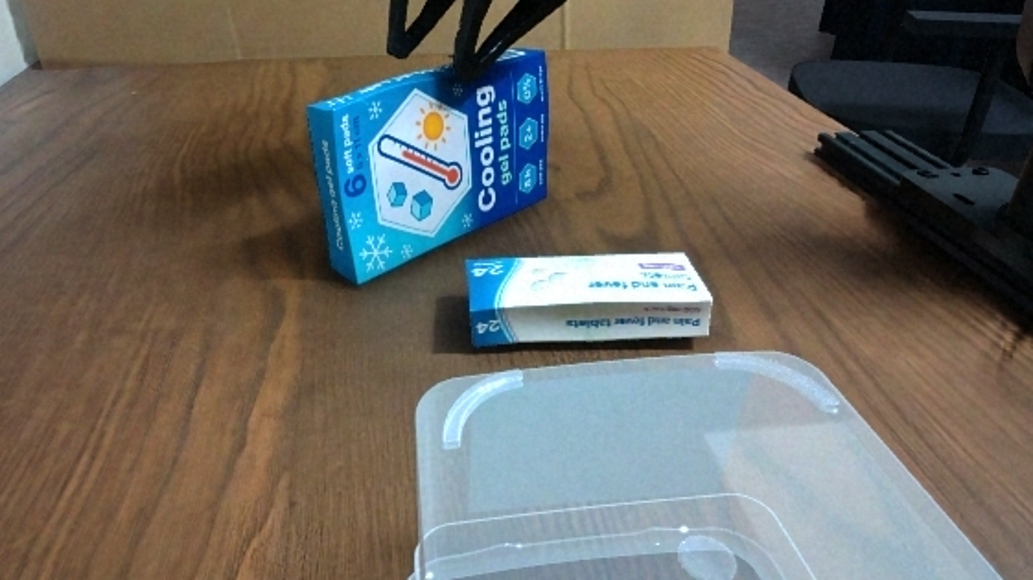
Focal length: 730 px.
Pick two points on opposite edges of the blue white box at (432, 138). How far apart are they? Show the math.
True size ≈ 10.7 cm
Opposite edges: (416, 72), (457, 237)
Size in the image = √((457 - 416)² + (237 - 72)²) = 170 px
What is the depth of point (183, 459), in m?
0.31
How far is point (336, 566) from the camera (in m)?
0.26
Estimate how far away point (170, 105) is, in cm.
70.5
